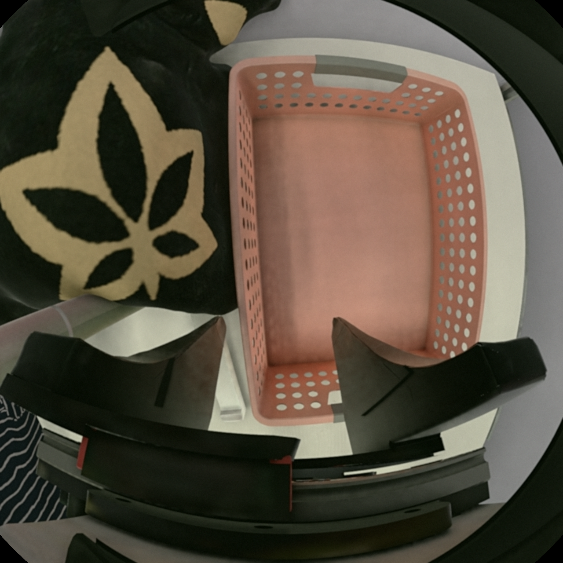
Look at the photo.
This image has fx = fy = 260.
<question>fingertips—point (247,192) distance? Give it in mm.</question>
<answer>Around 111 mm to point (247,192).</answer>
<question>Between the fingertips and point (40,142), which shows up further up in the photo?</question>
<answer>Point (40,142) is further up in the photo.</answer>
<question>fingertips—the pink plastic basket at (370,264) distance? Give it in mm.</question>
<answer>Around 153 mm to the pink plastic basket at (370,264).</answer>
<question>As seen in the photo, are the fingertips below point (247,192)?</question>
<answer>Yes.</answer>
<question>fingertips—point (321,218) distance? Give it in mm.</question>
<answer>Around 141 mm to point (321,218).</answer>
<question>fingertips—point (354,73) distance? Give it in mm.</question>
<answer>Around 198 mm to point (354,73).</answer>
